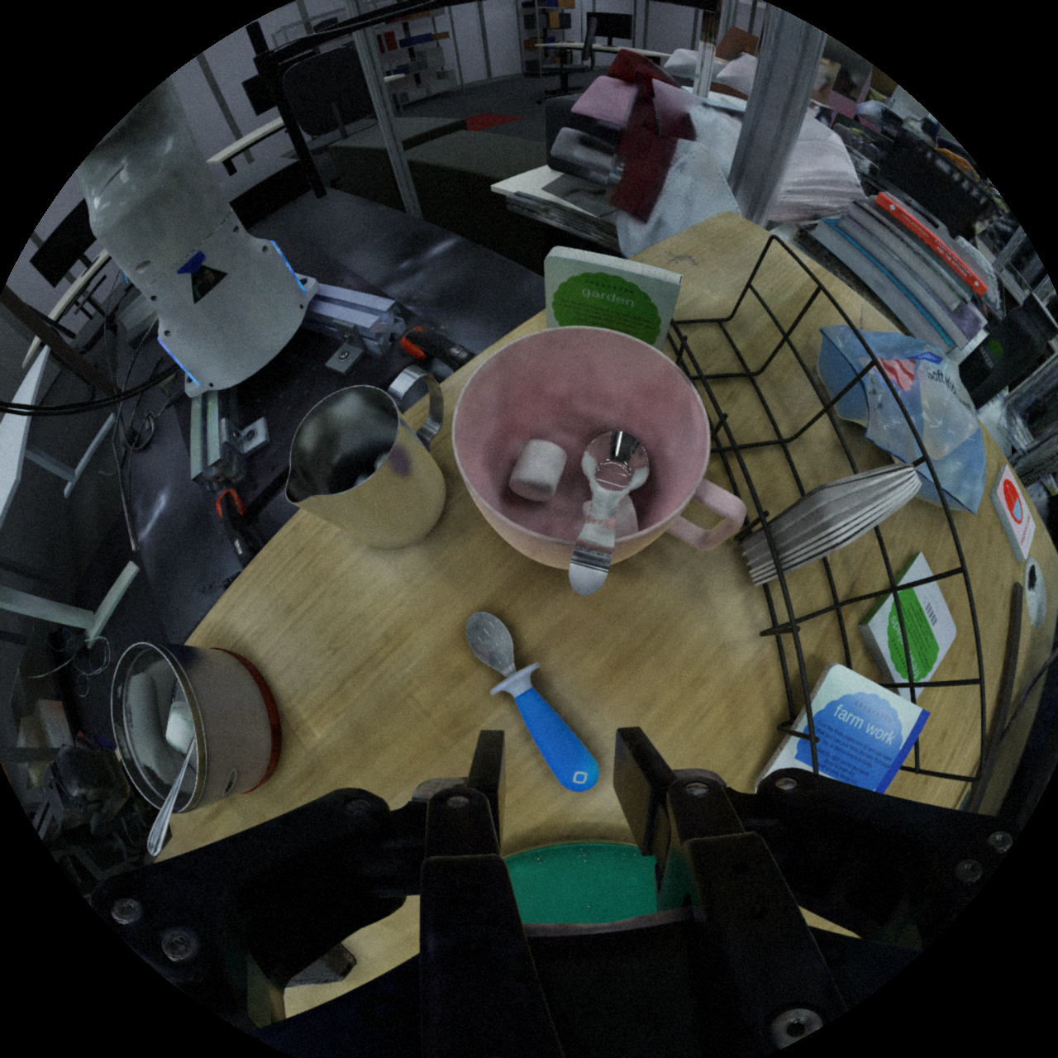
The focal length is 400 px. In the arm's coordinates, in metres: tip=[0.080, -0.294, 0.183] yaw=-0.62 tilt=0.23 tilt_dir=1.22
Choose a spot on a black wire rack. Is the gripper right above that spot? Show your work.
Black wire rack: at (762, 515)
Spot straight below the gripper: (557, 705)
Gap right in the picture ≈ 0.117 m
Gap up in the picture ≈ 0.102 m
Picture right, in the arm's axes = (cos(yaw), sin(yaw)) = (cos(-0.62), sin(-0.62)) = (0.814, -0.581)
Picture up, in the arm's axes = (-sin(yaw), cos(yaw)) = (0.581, 0.814)
Move = gap right × picture right + gap up × picture up = 0.117 × (0.814, -0.581) + 0.102 × (0.581, 0.814) = (0.154, 0.015) m
Goal = tip + move = (0.080, -0.294) + (0.154, 0.015) = (0.234, -0.279) m
Distance to move = √(0.154² + 0.015²) = 0.155 m
Lined up (within 0.02 m)? 0.155 ≥ 0.02, so no
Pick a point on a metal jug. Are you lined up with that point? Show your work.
Metal jug: at (331, 459)
Spot straight below the gripper: (557, 705)
Gap right in the picture ≈ -0.146 m
Gap up in the picture ≈ 0.150 m
Picture right, in the arm's axes = (cos(yaw), sin(yaw)) = (cos(-0.62), sin(-0.62)) = (0.814, -0.581)
Picture up, in the arm's axes = (-sin(yaw), cos(yaw)) = (0.581, 0.814)
Move = gap right × picture right + gap up × picture up = -0.146 × (0.814, -0.581) + 0.150 × (0.581, 0.814) = (-0.032, 0.207) m
Goal = tip + move = (0.080, -0.294) + (-0.032, 0.207) = (0.048, -0.087) m
Distance to move = √((-0.032)² + 0.207²) = 0.209 m
Lined up (within 0.02 m)? 0.209 ≥ 0.02, so no
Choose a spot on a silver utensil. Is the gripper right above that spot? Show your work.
Silver utensil: at (612, 455)
Spot straight below the gripper: (557, 705)
Gap right in the picture ≈ 0.039 m
Gap up in the picture ≈ 0.161 m
Picture right, in the arm's axes = (cos(yaw), sin(yaw)) = (cos(-0.62), sin(-0.62)) = (0.814, -0.581)
Picture up, in the arm's axes = (-sin(yaw), cos(yaw)) = (0.581, 0.814)
Move = gap right × picture right + gap up × picture up = 0.039 × (0.814, -0.581) + 0.161 × (0.581, 0.814) = (0.125, 0.108) m
Goal = tip + move = (0.080, -0.294) + (0.125, 0.108) = (0.205, -0.186) m
Distance to move = √(0.125² + 0.108²) = 0.165 m
Lined up (within 0.02 m)? 0.165 ≥ 0.02, so no
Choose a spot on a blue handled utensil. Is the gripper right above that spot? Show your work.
Blue handled utensil: at (575, 772)
Spot straight below the gripper: (557, 705)
Gap right in the picture ≈ 0.010 m
Gap up in the picture ≈ -0.037 m
Picture right, in the arm's axes = (cos(yaw), sin(yaw)) = (cos(-0.62), sin(-0.62)) = (0.814, -0.581)
Picture up, in the arm's axes = (-sin(yaw), cos(yaw)) = (0.581, 0.814)
Move = gap right × picture right + gap up × picture up = 0.010 × (0.814, -0.581) + (-0.037) × (0.581, 0.814) = (-0.013, -0.036) m
Goal = tip + move = (0.080, -0.294) + (-0.013, -0.036) = (0.067, -0.330) m
Distance to move = √((-0.013)² + (-0.036)²) = 0.038 m
Lined up (within 0.02 m)? 0.038 ≥ 0.02, so no
